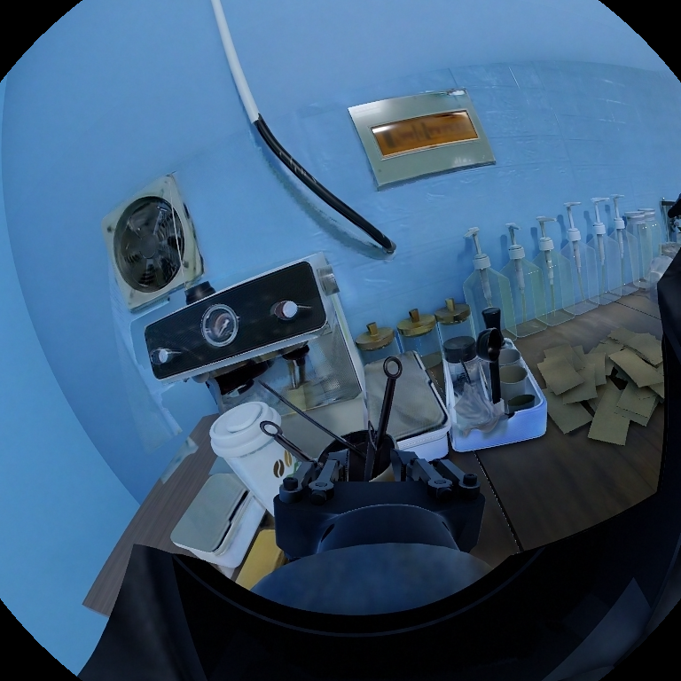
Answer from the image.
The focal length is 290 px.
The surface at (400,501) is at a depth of 110 mm.
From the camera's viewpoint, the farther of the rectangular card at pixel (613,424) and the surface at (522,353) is the surface at (522,353).
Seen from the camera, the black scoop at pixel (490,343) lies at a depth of 387 mm.
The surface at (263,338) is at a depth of 373 mm.
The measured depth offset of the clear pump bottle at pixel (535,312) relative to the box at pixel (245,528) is 254 mm.
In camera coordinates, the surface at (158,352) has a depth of 374 mm.
